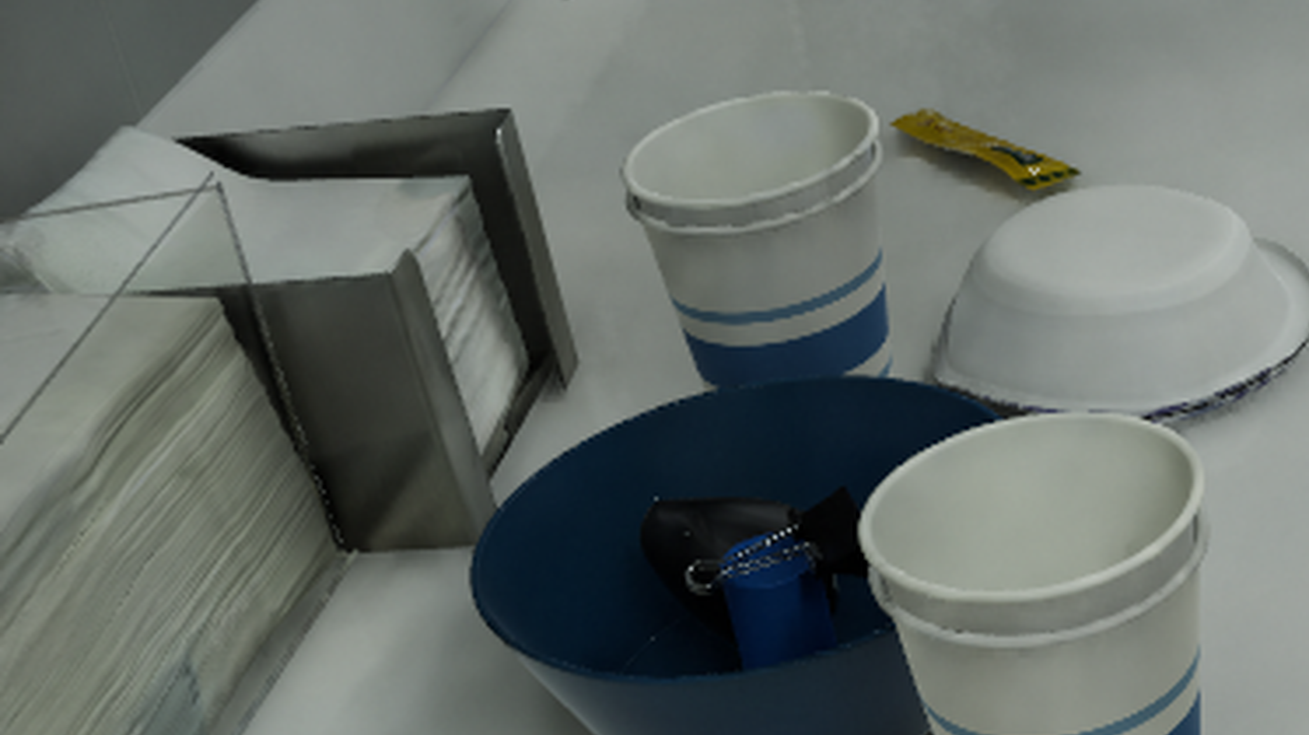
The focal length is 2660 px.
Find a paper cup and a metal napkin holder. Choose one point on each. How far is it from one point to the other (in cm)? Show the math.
Paper cup: pixel (995, 519), depth: about 72.4 cm
Metal napkin holder: pixel (383, 418), depth: about 93.9 cm
Offset in the image plane: about 21.3 cm
Depth offset = 93.9 - 72.4 = 21.5 cm
Straight-line distance = sqrt(offset in the image plane^2 + depth offset^2) = sqrt(21.3^2 + 21.5^2) = 30.3 cm
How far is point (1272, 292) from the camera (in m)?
0.988
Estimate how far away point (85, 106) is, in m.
1.057
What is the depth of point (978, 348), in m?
0.980
